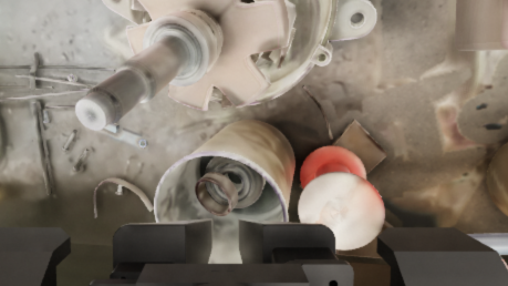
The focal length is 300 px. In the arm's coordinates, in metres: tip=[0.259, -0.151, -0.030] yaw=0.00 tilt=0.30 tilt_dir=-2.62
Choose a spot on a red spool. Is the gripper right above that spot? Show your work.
Red spool: pixel (362, 211)
Spot straight below the gripper: (243, 190)
Gap right in the image ≈ 0.085 m
Gap up in the image ≈ 0.005 m, after correcting for the viewing angle (in raw pixels, the point is below the landing spot)
Image right, in the arm's axes = (cos(yaw), sin(yaw)) = (cos(0.00), sin(0.00)) = (1.000, 0.000)
Image up, in the arm's axes = (-sin(yaw), cos(yaw)) = (0.000, 1.000)
Move = gap right * image right + gap up * image up = 0.085 * (1.000, 0.000) + 0.005 * (0.000, 1.000) = (0.085, 0.005) m
Target = tip + move = (0.259, -0.151) + (0.085, 0.005) = (0.344, -0.146) m
Distance to move = sqrt(0.085^2 + 0.005^2) = 0.085 m
Lined up (within 0.02 m)? 0.085 >= 0.02, so no
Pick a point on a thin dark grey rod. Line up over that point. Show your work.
Thin dark grey rod: pixel (44, 164)
Spot straight below the gripper: (243, 190)
Gap right in the image ≈ -0.244 m
Gap up in the image ≈ -0.017 m, after correcting for the viewing angle (in raw pixels, the point is above the landing spot)
Image right, in the arm's axes = (cos(yaw), sin(yaw)) = (cos(0.00), sin(0.00)) = (1.000, 0.000)
Image up, in the arm's axes = (-sin(yaw), cos(yaw)) = (0.000, 1.000)
Move = gap right * image right + gap up * image up = -0.244 * (1.000, 0.000) + (-0.017) * (0.000, 1.000) = (-0.244, -0.017) m
Target = tip + move = (0.259, -0.151) + (-0.244, -0.017) = (0.015, -0.168) m
Distance to move = sqrt((-0.244)^2 + (-0.017)^2) = 0.245 m
Lined up to begin with (within 0.02 m)? 0.245 >= 0.02, so no
